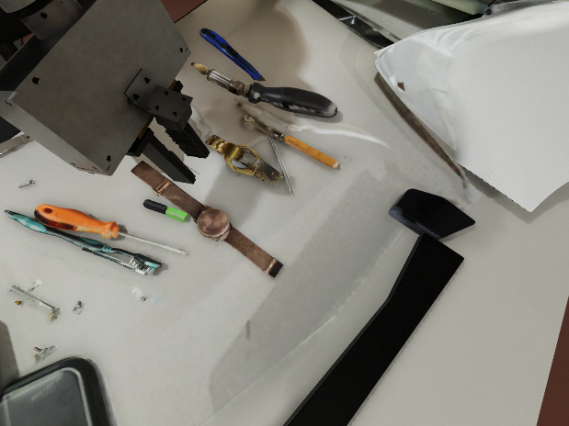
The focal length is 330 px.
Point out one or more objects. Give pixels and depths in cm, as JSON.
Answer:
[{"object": "copper-brown watch", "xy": [214, 218], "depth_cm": 39.8}, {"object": "gold watch", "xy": [246, 159], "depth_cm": 42.9}, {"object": "white plastic bag", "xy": [502, 86], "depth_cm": 41.2}, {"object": "orange screwdriver", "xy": [62, 218], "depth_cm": 34.9}]

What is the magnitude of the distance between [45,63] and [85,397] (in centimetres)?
29.0

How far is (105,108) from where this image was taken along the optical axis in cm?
23.0

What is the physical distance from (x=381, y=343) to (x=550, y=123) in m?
0.352

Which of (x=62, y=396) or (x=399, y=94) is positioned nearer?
(x=62, y=396)

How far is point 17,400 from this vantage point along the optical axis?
294 millimetres

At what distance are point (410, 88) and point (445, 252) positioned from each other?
0.732 ft

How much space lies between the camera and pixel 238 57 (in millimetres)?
492

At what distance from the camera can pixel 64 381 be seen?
30.6cm

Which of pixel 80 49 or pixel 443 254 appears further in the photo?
pixel 443 254

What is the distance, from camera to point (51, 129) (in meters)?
0.201

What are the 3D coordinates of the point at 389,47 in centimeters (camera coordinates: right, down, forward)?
(17.1, -27.5, 53.0)

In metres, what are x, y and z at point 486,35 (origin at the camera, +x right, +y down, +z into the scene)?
(0.263, -0.233, 0.424)

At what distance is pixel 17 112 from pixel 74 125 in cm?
3.1

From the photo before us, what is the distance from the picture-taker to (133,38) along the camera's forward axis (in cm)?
23.9

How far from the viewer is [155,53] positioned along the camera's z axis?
0.260 m

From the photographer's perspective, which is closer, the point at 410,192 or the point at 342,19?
the point at 410,192

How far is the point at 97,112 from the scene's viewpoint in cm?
22.6
